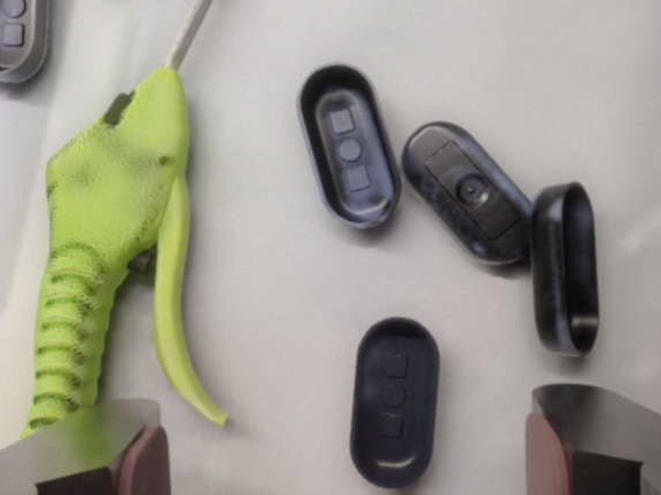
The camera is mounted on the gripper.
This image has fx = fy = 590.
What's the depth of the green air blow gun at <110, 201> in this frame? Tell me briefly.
I'd estimate 19.6 cm.
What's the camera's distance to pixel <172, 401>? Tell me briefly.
It's about 21.7 cm away.
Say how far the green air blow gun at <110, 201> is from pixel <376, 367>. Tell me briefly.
10.6 cm or so.
